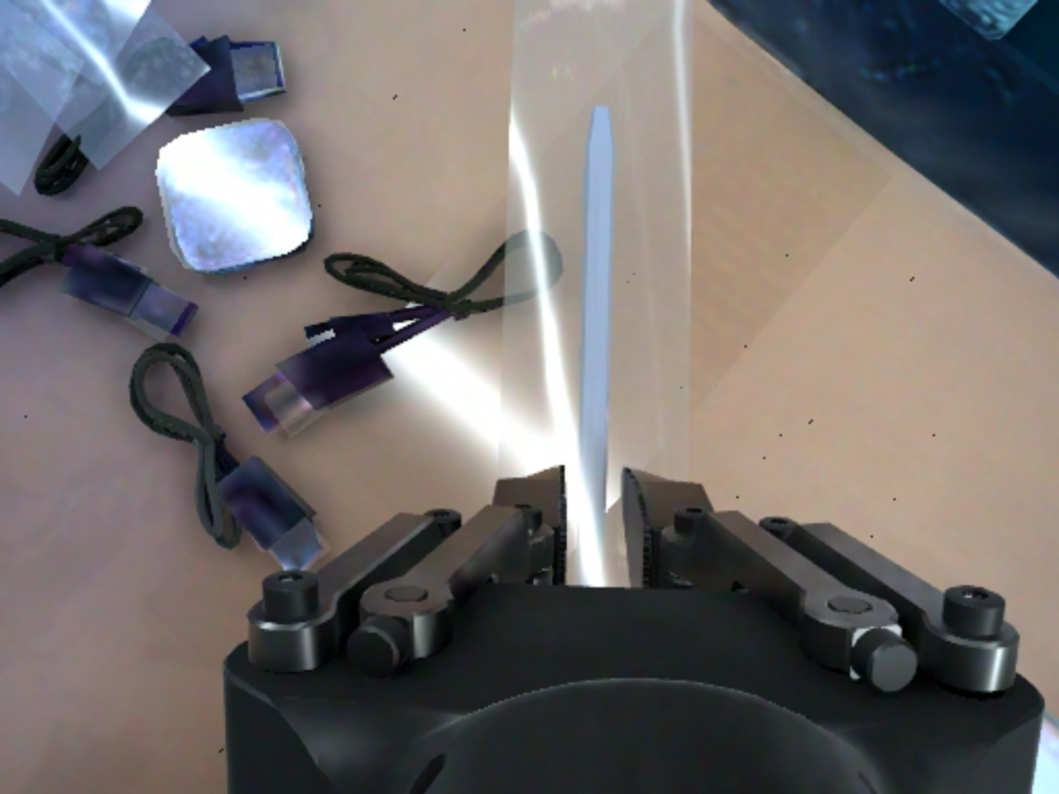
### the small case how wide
1.6 inches, roughly.

